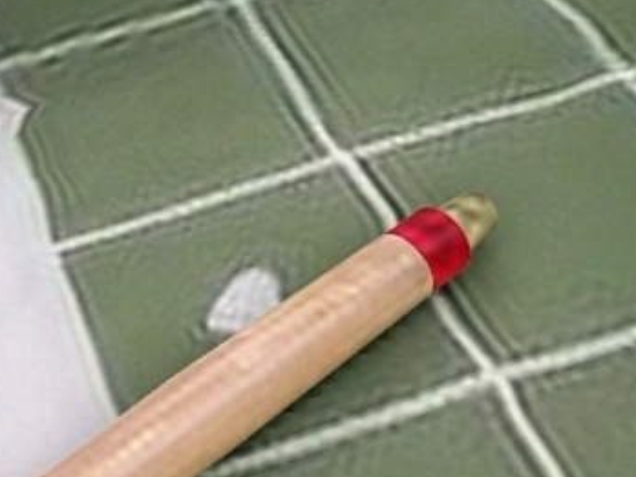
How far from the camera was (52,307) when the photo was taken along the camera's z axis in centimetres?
15.3

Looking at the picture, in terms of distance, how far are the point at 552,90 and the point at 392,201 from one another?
37 millimetres

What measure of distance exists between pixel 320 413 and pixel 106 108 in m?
0.073

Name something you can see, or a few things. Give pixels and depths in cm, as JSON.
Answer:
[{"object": "wooden stick", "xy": [366, 284], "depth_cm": 14.2}]

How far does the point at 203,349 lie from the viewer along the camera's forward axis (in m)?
0.149

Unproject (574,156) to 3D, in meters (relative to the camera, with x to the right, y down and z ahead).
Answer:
(0.038, -0.012, 0.175)

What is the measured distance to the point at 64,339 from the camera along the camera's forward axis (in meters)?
0.149

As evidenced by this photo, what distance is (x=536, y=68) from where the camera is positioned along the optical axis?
0.190m

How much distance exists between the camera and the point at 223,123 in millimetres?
180

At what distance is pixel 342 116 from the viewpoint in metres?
0.181

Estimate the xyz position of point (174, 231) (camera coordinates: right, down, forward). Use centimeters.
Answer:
(-2.3, -0.1, 16.3)

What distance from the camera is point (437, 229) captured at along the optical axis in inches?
5.86

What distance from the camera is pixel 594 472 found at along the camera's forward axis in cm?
13.7
